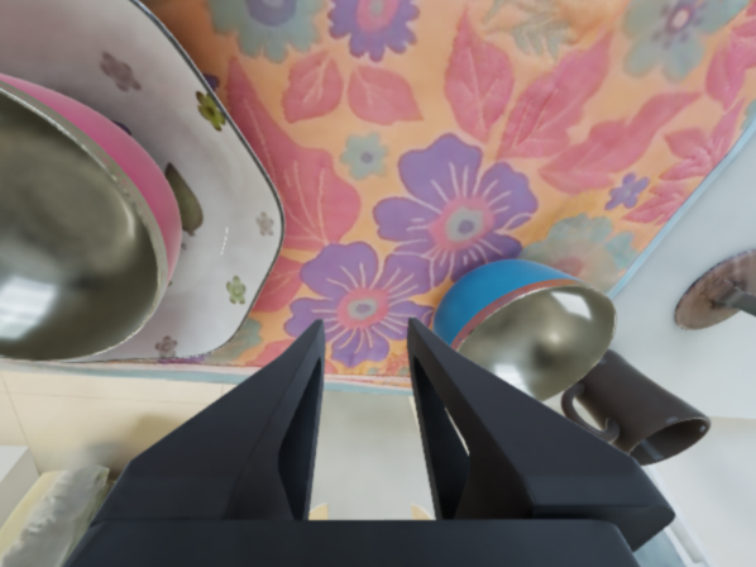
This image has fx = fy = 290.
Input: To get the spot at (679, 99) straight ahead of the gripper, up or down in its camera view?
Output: up
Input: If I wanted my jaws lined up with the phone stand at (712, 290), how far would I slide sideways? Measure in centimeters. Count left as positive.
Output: -35.1
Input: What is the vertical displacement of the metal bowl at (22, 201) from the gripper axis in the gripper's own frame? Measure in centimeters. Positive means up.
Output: 3.5
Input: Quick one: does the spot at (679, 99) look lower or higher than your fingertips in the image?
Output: higher
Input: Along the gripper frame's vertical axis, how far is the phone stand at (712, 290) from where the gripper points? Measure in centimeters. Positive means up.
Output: -8.2
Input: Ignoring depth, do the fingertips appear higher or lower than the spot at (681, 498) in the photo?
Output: higher
